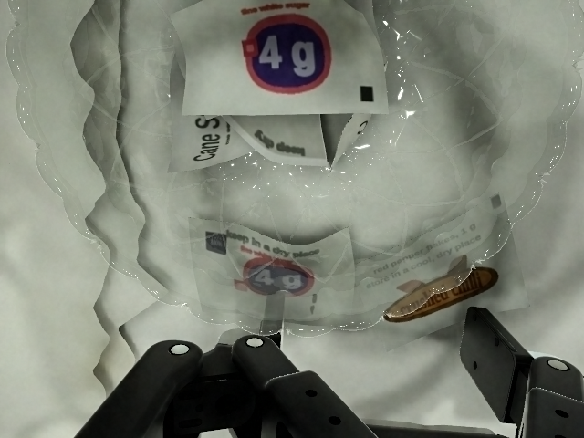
Is the spot at pixel column 582, row 369 less than 0.05 m from where the fingers end?
(A) No
(B) Yes
Answer: A
